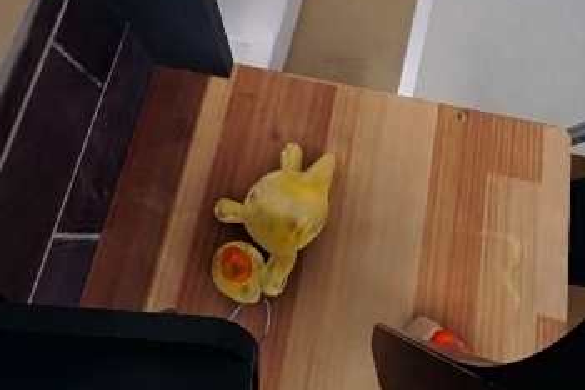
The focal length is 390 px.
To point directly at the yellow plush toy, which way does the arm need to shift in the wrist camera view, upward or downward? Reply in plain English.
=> The answer is up.
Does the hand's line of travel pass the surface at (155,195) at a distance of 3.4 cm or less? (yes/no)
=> no
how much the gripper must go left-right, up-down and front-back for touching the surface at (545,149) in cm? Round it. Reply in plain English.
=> 15 cm to the right, 3 cm up and 10 cm forward in the hand's frame.
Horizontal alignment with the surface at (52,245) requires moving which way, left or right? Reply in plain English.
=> Left, judging by the image.
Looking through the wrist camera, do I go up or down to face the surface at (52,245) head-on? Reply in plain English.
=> Up, in the camera frame.
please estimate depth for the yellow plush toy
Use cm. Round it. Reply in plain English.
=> Close to 18 cm.
